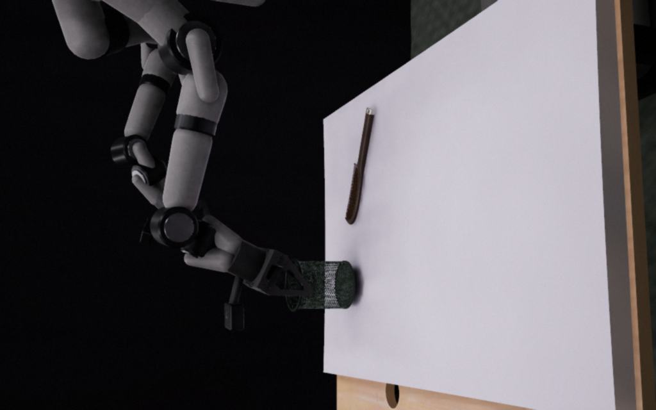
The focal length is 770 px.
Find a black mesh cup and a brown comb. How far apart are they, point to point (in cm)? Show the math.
Black mesh cup: at (347, 296), depth ≈ 130.8 cm
Brown comb: at (366, 138), depth ≈ 131.7 cm
Difference across the image ≈ 27.2 cm
Depth difference = 131.7 − 130.8 = 0.9 cm
Straight-line distance = √(difference across the image² + depth difference²) = √(27.2² + 0.9²) = 27.2 cm
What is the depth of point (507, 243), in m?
0.920
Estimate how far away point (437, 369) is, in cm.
106.5
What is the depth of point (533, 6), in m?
0.898
